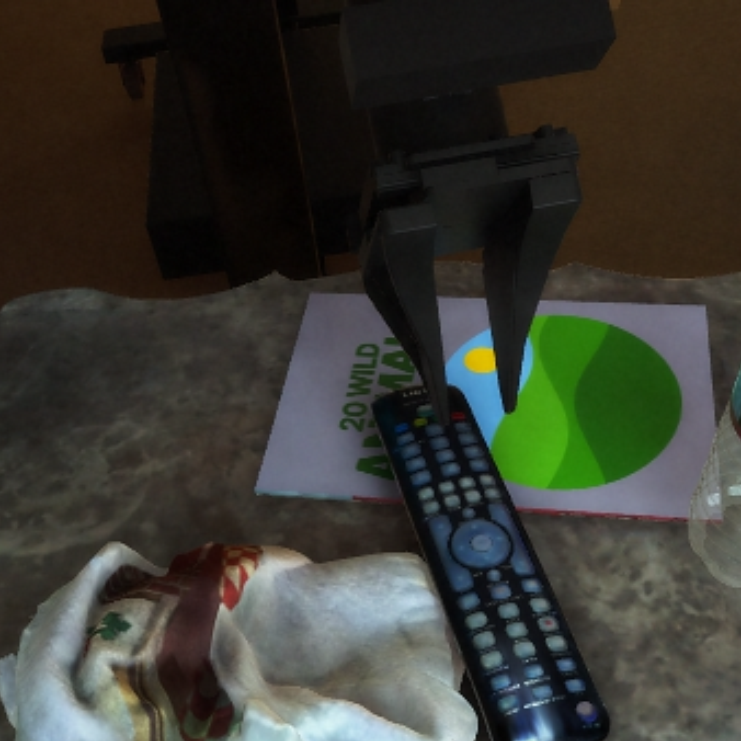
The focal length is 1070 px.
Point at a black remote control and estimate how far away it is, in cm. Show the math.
Position in the image: (514, 593)
Opposite edges: (436, 590), (536, 553)
Size in the image = sqrt((536 - 436)^2 + (590 - 553)^2) = 107 px
True size: about 4.9 cm
Distance = focal length * true size / size in the image = 1070 * 4.9 / 107 = 49.0 cm
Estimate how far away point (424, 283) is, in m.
0.437
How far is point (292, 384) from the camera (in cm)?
58.6
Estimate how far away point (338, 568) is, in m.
0.474
